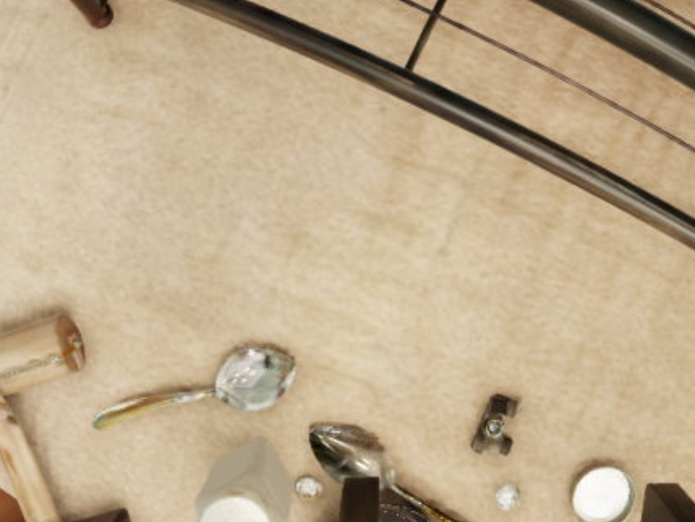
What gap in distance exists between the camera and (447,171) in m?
0.529

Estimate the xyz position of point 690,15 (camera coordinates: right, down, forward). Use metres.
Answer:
(0.228, -0.170, 0.526)

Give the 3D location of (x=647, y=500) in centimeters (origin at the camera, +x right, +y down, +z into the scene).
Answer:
(6.0, 4.7, 15.7)

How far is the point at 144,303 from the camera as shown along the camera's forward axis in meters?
0.531

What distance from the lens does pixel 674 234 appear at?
0.388 metres

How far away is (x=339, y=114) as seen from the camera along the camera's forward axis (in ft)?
1.731

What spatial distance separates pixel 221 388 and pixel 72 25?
0.257 m

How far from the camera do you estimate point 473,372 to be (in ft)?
1.750

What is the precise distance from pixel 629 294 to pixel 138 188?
32.3 cm

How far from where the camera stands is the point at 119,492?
0.535 metres

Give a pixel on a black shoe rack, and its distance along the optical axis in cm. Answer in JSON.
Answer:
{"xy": [603, 4], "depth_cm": 21.0}

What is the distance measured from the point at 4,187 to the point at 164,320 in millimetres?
141

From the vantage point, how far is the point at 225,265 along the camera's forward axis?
1.740 feet

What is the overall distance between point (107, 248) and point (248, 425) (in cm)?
14.5

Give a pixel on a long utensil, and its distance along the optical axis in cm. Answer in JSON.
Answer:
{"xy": [237, 380], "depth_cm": 52.9}

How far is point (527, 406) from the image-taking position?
1.753 feet
